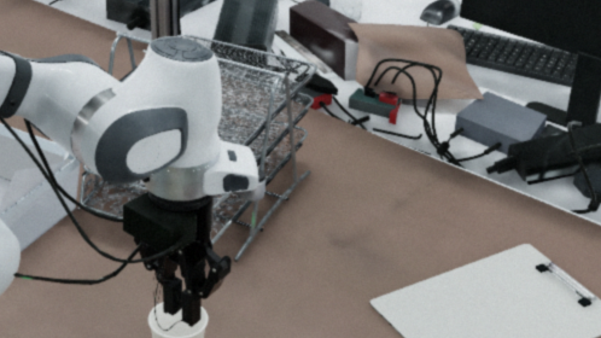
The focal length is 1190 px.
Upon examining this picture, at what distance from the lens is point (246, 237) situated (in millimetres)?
1894

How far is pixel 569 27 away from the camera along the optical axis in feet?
7.138

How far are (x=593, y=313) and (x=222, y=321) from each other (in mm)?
543

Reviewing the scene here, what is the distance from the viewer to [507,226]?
195.7cm

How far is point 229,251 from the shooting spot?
6.102 ft

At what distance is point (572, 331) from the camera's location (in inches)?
68.48

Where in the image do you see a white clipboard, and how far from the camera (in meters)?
(457, 306), 1.773 meters

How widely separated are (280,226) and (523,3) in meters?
0.662

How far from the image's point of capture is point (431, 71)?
7.118 ft

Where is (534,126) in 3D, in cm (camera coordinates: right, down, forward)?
(42.2, -7.8, 217.6)

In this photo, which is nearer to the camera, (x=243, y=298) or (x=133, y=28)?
(x=243, y=298)

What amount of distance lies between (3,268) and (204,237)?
0.824 ft

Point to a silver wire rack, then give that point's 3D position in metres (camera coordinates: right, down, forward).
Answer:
[262, 156], at (-0.059, -0.020, 1.826)

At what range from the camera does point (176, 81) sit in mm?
1238

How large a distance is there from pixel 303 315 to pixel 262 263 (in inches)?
5.29

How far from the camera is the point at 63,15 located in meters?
2.539

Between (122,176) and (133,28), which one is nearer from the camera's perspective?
(122,176)

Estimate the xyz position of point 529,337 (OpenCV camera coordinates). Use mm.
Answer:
(325, 239, 1723)
